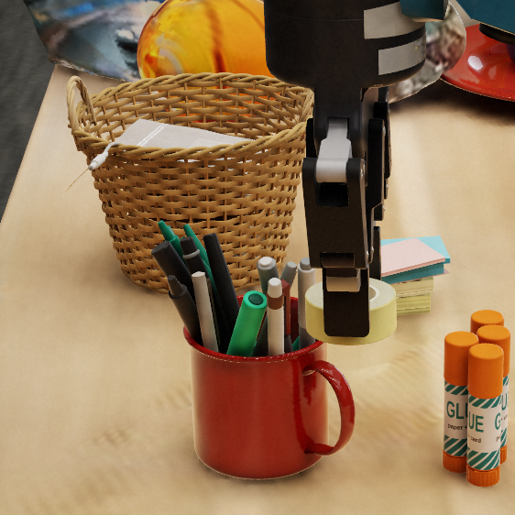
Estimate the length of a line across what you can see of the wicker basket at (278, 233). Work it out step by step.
Real size ≈ 14.4 cm
Edge pixels: (93, 185), (300, 180)
Size in pixels = √((300 − 93)² + (185 − 180)²) = 207 px
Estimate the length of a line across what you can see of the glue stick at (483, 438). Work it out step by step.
Real size ≈ 1.8 cm
Edge pixels: (467, 438), (500, 439)
Size in pixels = √((500 − 467)² + (439 − 438)²) = 33 px
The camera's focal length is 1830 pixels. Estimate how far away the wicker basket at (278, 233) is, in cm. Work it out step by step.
Depth = focal length × real size ÷ size in pixels = 1830 × 14.4 ÷ 207 = 127.3 cm
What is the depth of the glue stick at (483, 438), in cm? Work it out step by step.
Depth = focal length × real size ÷ size in pixels = 1830 × 1.8 ÷ 33 = 99.8 cm
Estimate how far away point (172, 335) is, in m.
1.22
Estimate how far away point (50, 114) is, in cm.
163.0
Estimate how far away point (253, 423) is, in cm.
102.9
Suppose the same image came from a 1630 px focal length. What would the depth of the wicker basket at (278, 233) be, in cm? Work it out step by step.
Depth = focal length × real size ÷ size in pixels = 1630 × 14.4 ÷ 207 = 113.4 cm
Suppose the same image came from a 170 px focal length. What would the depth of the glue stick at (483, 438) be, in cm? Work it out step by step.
Depth = focal length × real size ÷ size in pixels = 170 × 1.8 ÷ 33 = 9.3 cm
